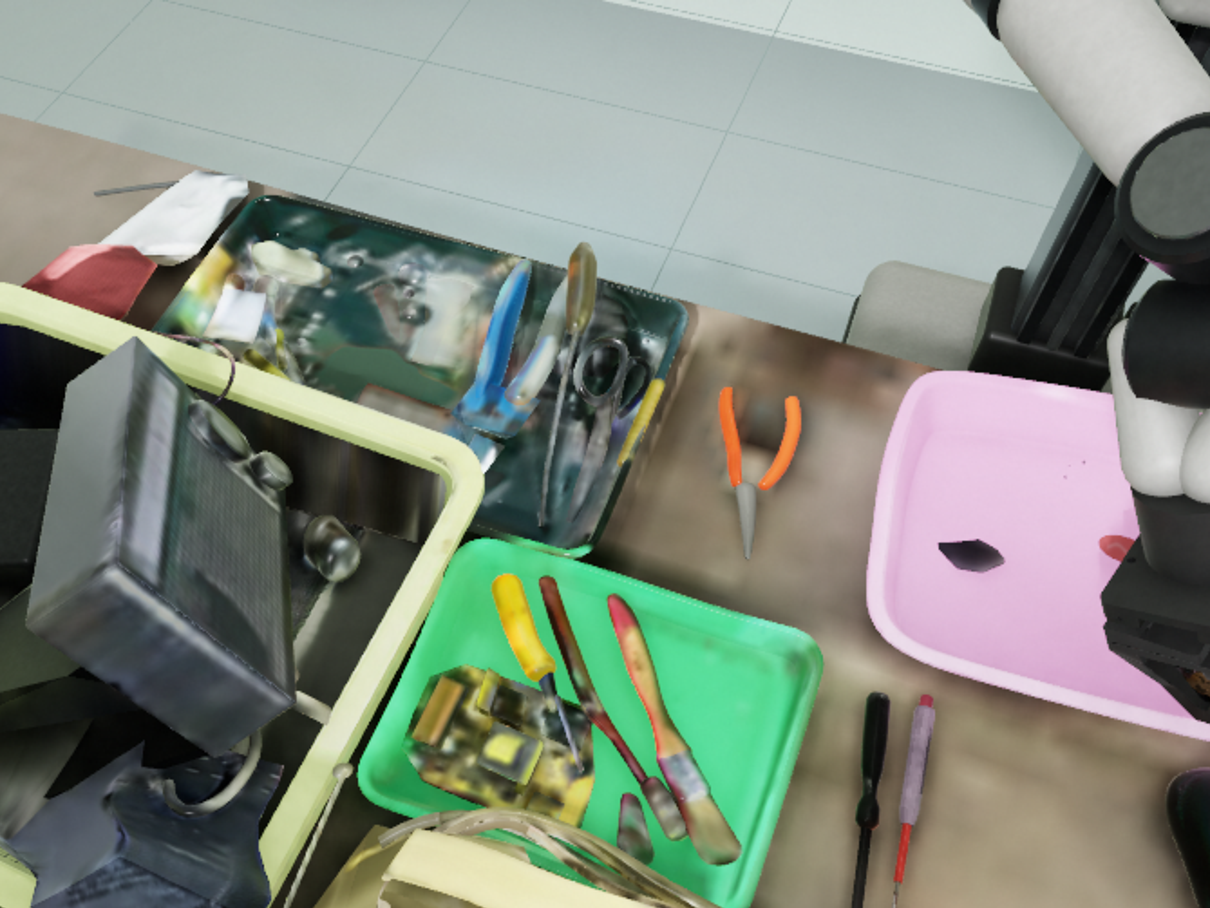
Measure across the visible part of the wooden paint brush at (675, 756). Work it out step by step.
Actual span ≈ 16.4 cm
Opposite edges: (607, 607), (725, 864)
Span in pixels = √((725 − 607)² + (864 − 607)²) = 283 px
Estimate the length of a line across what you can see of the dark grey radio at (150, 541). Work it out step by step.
Actual span ≈ 15.5 cm
Opposite edges: (54, 458), (294, 664)
Span in pixels = √((294 − 54)² + (664 − 458)²) = 316 px
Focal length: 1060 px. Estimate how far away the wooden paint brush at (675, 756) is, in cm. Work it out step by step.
Depth = focal length × actual span / span in pixels = 1060 × 16.4 / 283 = 61.4 cm
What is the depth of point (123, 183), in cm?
85.8
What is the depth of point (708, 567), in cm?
67.7
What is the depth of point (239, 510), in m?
0.565
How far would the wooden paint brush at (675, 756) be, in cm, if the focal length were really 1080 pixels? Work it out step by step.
Depth = focal length × actual span / span in pixels = 1080 × 16.4 / 283 = 62.6 cm
